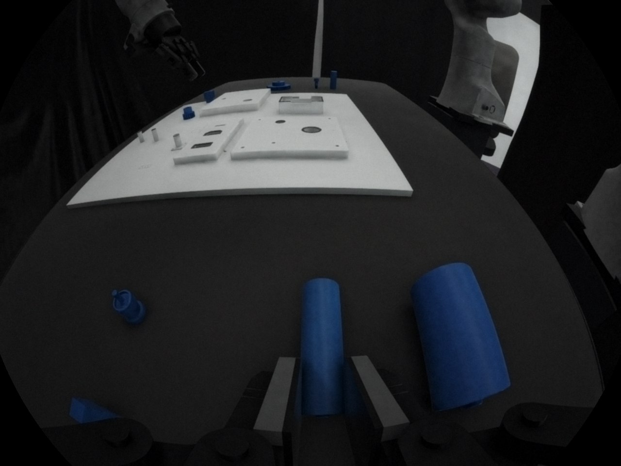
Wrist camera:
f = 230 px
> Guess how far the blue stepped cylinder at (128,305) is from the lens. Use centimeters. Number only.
8.6
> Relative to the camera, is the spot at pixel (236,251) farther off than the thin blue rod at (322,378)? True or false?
true
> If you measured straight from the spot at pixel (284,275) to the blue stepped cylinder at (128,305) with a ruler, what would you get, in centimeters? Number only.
8.7
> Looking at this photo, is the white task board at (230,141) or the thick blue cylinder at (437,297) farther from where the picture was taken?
white task board
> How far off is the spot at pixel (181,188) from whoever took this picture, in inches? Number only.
6.8
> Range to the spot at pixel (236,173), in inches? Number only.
7.3
